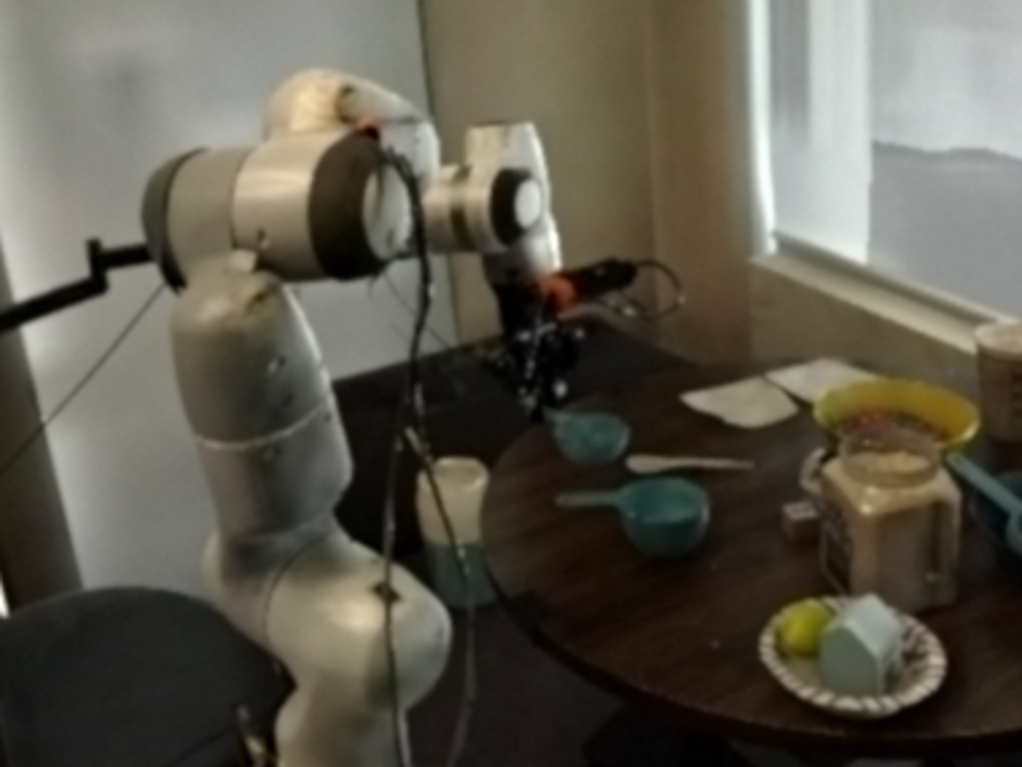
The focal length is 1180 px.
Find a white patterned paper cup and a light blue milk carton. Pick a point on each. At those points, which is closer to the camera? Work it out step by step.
White patterned paper cup: pixel (1020, 391), depth ≈ 136.4 cm
Light blue milk carton: pixel (867, 623), depth ≈ 99.5 cm
Depths: 99.5 < 136.4
Answer: light blue milk carton
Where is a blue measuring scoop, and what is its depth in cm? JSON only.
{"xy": [606, 437], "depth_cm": 136.3}
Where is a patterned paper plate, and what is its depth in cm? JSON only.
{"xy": [926, 660], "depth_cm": 100.8}
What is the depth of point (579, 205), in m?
2.890
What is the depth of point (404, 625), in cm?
88.1
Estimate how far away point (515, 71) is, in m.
2.727
